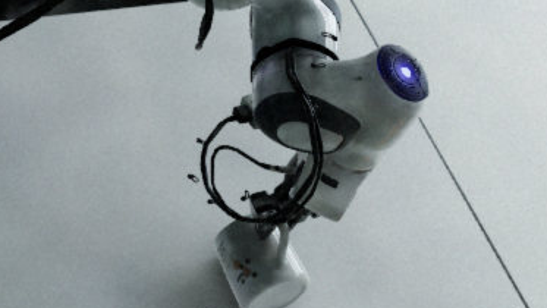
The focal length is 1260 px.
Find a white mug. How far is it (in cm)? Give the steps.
Location: (264, 288)
Opposite edges: (227, 277), (294, 250)
Span in pixels = √((294 − 227)² + (277 − 250)²) = 72 px
Physical span ≈ 9.2 cm
Distance from the camera = focal length × physical span ÷ span in pixels = 1260 × 9.2 ÷ 72 = 161.0 cm
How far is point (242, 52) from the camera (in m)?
1.886
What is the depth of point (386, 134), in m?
1.328
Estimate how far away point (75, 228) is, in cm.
161.2
